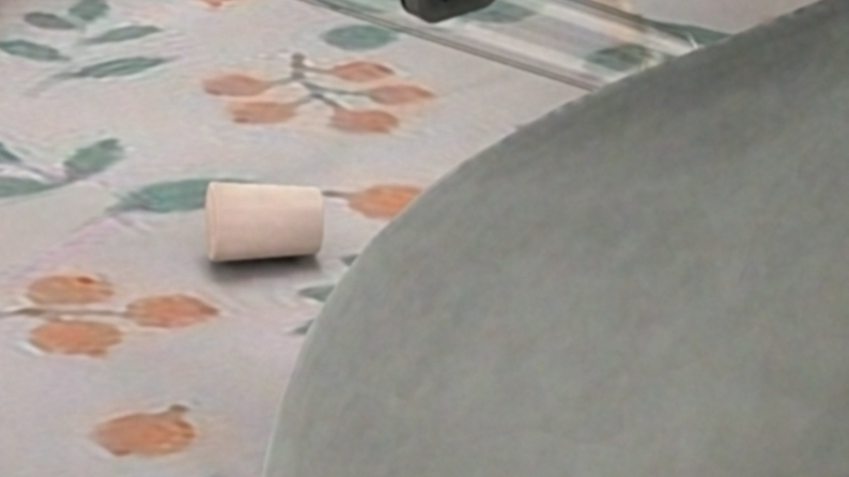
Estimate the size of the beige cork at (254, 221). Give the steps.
Physical size ≈ 3.0 cm
Opposite edges: (205, 221), (323, 221)
Size in the image = 323 - 205 = 118 px
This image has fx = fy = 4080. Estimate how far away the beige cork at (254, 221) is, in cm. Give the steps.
Depth = focal length * physical size / size in the image = 4080 * 3.0 / 118 = 103.7 cm
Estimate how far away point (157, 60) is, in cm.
114.9
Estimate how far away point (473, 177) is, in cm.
37.1
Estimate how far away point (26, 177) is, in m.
1.063
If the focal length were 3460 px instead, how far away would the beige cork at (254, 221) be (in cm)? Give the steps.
Depth = focal length * physical size / size in the image = 3460 * 3.0 / 118 = 88.0 cm
